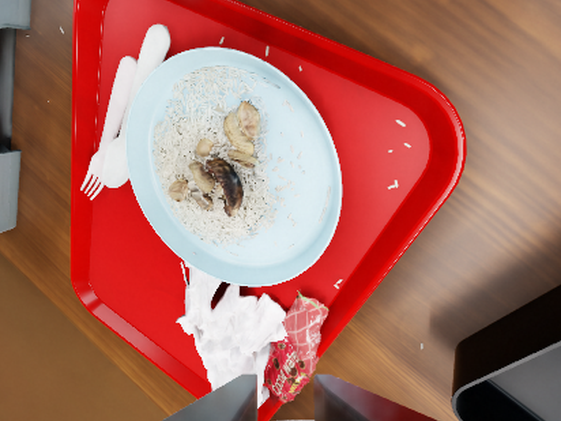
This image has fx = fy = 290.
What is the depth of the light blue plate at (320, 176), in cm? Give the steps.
True size ≈ 18.5 cm
Edges: (177, 54), (289, 279)
Size in the image = √((289 − 177)² + (279 − 54)²) = 251 px
Distance from the camera = focal length × true size / size in the image = 290 × 18.5 / 251 = 21.4 cm
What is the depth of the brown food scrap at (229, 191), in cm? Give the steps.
True size ≈ 4.2 cm
Edges: (213, 159), (238, 209)
Size in the image = √((238 − 213)² + (209 − 159)²) = 56 px
Distance from the camera = focal length × true size / size in the image = 290 × 4.2 / 56 = 21.8 cm
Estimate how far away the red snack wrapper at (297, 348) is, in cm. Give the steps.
True size ≈ 3.8 cm
Edges: (279, 340), (318, 358)
Size in the image = √((318 − 279)² + (358 − 340)²) = 43 px
Distance from the camera = focal length × true size / size in the image = 290 × 3.8 / 43 = 25.6 cm
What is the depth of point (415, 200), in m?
0.182
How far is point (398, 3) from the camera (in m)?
0.160
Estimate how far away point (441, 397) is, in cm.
23.6
